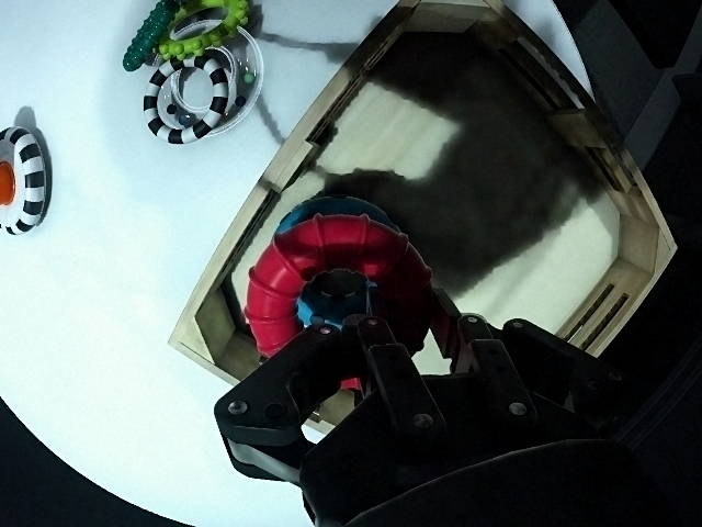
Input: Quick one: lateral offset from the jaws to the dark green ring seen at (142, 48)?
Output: About 15.4 cm left, I think.
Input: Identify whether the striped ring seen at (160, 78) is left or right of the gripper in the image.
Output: Easy: left.
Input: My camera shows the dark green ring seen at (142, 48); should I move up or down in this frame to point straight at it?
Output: Up, toward the dark green ring seen at (142, 48).
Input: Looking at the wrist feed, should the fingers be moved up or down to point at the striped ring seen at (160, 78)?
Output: Shift up.
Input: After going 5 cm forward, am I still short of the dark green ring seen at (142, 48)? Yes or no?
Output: No
